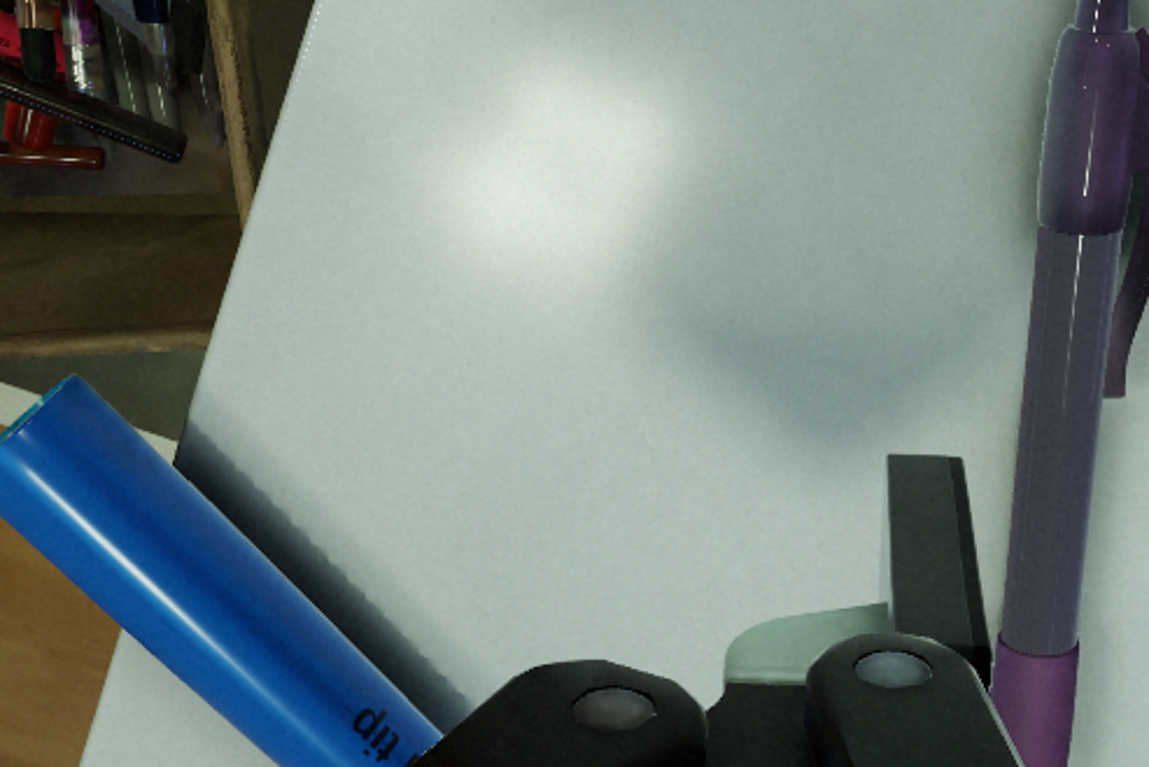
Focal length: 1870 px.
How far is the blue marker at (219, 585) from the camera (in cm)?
22.7
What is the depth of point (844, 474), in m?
0.247
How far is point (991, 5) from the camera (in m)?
0.222
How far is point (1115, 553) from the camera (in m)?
0.254
